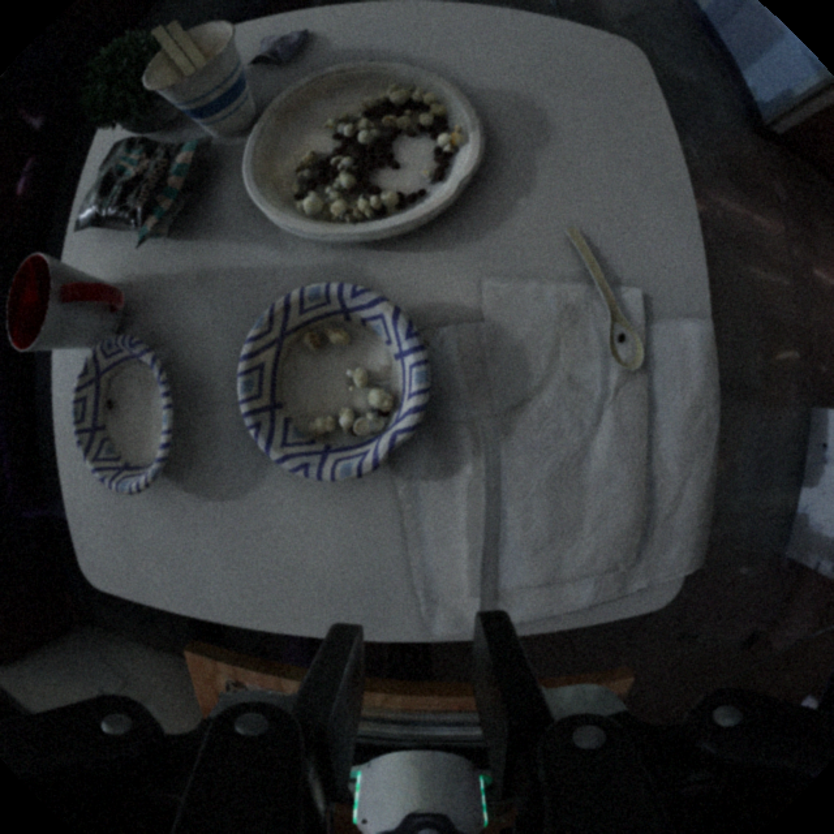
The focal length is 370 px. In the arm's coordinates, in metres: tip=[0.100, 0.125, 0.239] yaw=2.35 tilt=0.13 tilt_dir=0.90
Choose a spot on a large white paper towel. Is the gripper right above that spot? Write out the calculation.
Large white paper towel: at (450, 448)
Spot straight below the gripper: (413, 454)
Gap right in the picture: about 0.030 m
Gap up in the picture: about 0.006 m
Picture right, in the arm's axes = (cos(yaw), sin(yaw)) = (cos(2.35), sin(2.35)) = (-0.703, 0.711)
Picture up, in the arm's axes = (-sin(yaw), cos(yaw)) = (-0.711, -0.703)
Move = gap right * picture right + gap up * picture up = 0.030 * (-0.703, 0.711) + 0.006 * (-0.711, -0.703) = (-0.025, 0.017) m
Goal = tip + move = (0.100, 0.125) + (-0.025, 0.017) = (0.075, 0.142) m
Length of the move = sqrt((-0.025)^2 + 0.017^2) = 0.030 m
Lined up (within 0.02 m)? 0.030 >= 0.02, so no
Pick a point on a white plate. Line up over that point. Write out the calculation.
White plate: at (295, 130)
Spot straight below the gripper: (413, 454)
Gap right in the picture: about -0.119 m
Gap up in the picture: about 0.314 m
Picture right, in the arm's axes = (cos(yaw), sin(yaw)) = (cos(2.35), sin(2.35)) = (-0.703, 0.711)
Picture up, in the arm's axes = (-sin(yaw), cos(yaw)) = (-0.711, -0.703)
Move = gap right * picture right + gap up * picture up = -0.119 * (-0.703, 0.711) + 0.314 * (-0.711, -0.703) = (-0.140, -0.305) m
Goal = tip + move = (0.100, 0.125) + (-0.140, -0.305) = (-0.040, -0.180) m
Length of the move = sqrt((-0.140)^2 + (-0.305)^2) = 0.336 m
Lined up to begin with (within 0.02 m)? 0.336 >= 0.02, so no
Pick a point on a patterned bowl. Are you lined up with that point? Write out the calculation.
Patterned bowl: at (287, 366)
Spot straight below the gripper: (413, 454)
Gap right in the picture: about -0.107 m
Gap up in the picture: about 0.074 m
Picture right, in the arm's axes = (cos(yaw), sin(yaw)) = (cos(2.35), sin(2.35)) = (-0.703, 0.711)
Picture up, in the arm's axes = (-sin(yaw), cos(yaw)) = (-0.711, -0.703)
Move = gap right * picture right + gap up * picture up = -0.107 * (-0.703, 0.711) + 0.074 * (-0.711, -0.703) = (0.023, -0.128) m
Goal = tip + move = (0.100, 0.125) + (0.023, -0.128) = (0.123, -0.003) m
Length of the move = sqrt(0.023^2 + (-0.128)^2) = 0.130 m
Lined up (within 0.02 m)? 0.130 >= 0.02, so no
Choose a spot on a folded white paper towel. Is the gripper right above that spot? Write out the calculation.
Folded white paper towel: at (576, 494)
Spot straight below the gripper: (413, 454)
Gap right in the picture: about 0.148 m
Gap up in the picture: about -0.038 m
Picture right, in the arm's axes = (cos(yaw), sin(yaw)) = (cos(2.35), sin(2.35)) = (-0.703, 0.711)
Picture up, in the arm's axes = (-sin(yaw), cos(yaw)) = (-0.711, -0.703)
Move = gap right * picture right + gap up * picture up = 0.148 * (-0.703, 0.711) + (-0.038) * (-0.711, -0.703) = (-0.077, 0.132) m
Goal = tip + move = (0.100, 0.125) + (-0.077, 0.132) = (0.023, 0.257) m
Length of the move = sqrt((-0.077)^2 + 0.132^2) = 0.153 m
Lined up (within 0.02 m)? 0.153 >= 0.02, so no
